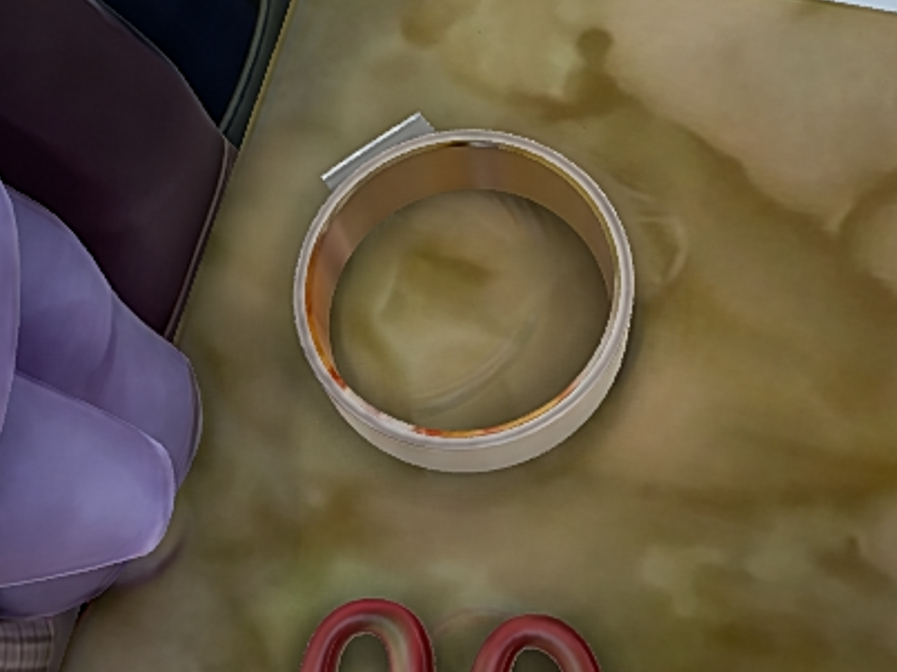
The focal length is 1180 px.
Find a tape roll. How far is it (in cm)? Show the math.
Position in the image: (346, 221)
Edges: (425, 467), (499, 131)
Size in the image = √((499 − 425)² + (467 − 131)²) = 344 px
Actual size ≈ 8.9 cm
Distance = focal length × actual size ÷ size in the image = 1180 × 8.9 ÷ 344 = 30.5 cm
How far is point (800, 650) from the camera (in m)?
0.292
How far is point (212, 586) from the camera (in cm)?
31.4
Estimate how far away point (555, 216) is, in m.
0.324
